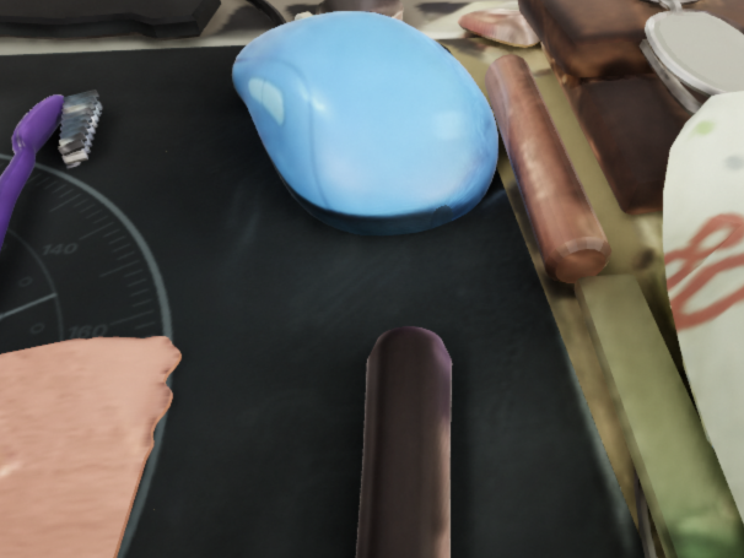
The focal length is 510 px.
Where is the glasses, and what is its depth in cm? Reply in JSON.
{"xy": [674, 39], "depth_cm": 16.0}
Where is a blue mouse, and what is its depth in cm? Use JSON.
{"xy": [387, 141], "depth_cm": 14.7}
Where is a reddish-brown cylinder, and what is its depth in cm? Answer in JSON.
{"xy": [505, 95], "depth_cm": 17.9}
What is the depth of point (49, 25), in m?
0.239
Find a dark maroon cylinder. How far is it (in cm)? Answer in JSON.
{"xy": [411, 415], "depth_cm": 10.0}
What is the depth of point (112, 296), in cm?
14.4
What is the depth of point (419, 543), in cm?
8.6
